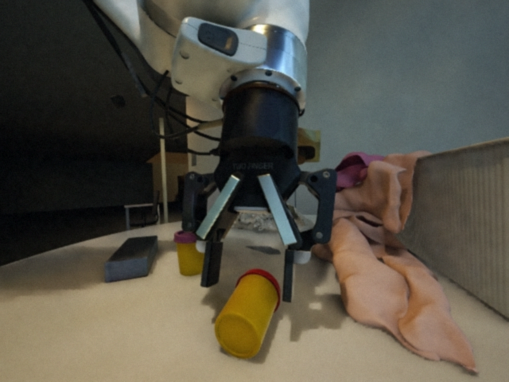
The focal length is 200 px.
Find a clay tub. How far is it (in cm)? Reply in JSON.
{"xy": [246, 324], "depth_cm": 13.7}
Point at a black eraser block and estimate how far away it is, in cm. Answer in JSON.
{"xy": [134, 262], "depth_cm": 26.5}
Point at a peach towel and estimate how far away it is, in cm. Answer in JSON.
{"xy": [404, 301], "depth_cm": 18.7}
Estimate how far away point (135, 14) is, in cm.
24.2
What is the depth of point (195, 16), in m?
0.174
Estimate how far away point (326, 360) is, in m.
0.140
